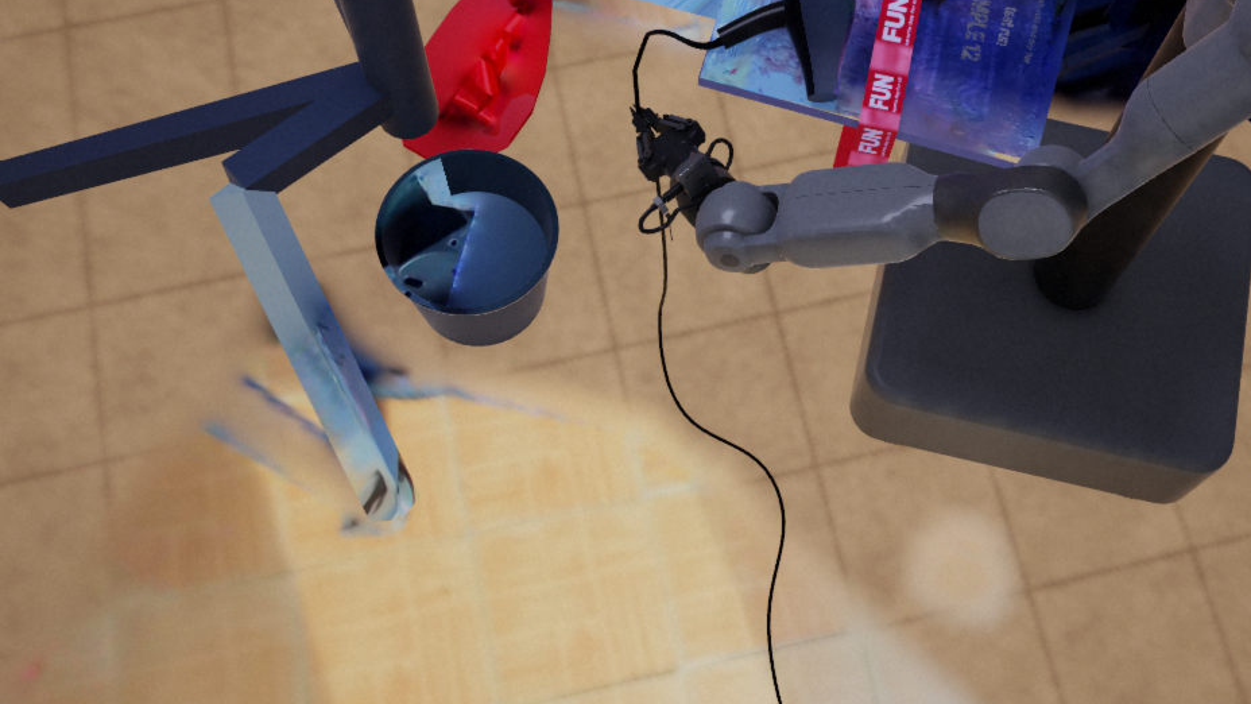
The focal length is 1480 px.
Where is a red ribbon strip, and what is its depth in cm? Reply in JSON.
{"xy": [880, 93], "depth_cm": 172.7}
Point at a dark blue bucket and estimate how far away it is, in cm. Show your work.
Position in the image: (471, 208)
Edges: (410, 168), (539, 312)
Span in the image = √((539 − 410)² + (312 − 168)²) = 193 px
Actual span ≈ 32.8 cm
Depth = focal length × actual span ÷ span in the image = 1480 × 32.8 ÷ 193 = 251.5 cm
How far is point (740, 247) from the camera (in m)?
1.67
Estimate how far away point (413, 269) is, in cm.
250.4
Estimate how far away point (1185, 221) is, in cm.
242.7
